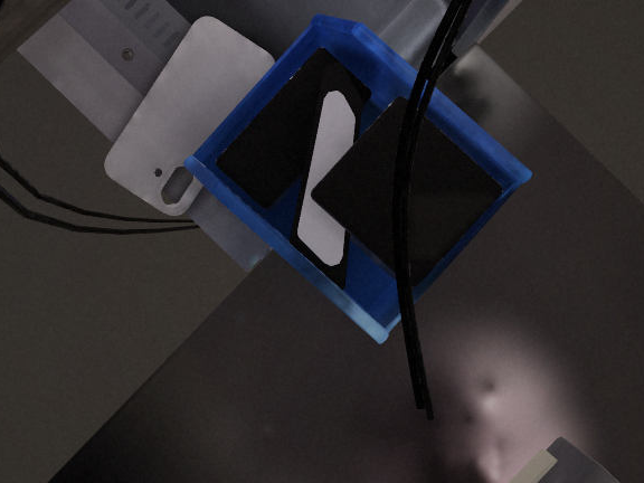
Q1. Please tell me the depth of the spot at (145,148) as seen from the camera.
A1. I'd say 58.1 cm.

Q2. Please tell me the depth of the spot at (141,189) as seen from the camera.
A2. I'd say 58.1 cm.

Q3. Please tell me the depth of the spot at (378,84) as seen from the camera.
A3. I'd say 53.2 cm.

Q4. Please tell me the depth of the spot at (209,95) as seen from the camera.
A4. I'd say 58.2 cm.

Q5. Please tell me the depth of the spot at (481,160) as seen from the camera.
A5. I'd say 49.8 cm.

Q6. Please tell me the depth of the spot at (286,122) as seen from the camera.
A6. I'd say 53.2 cm.

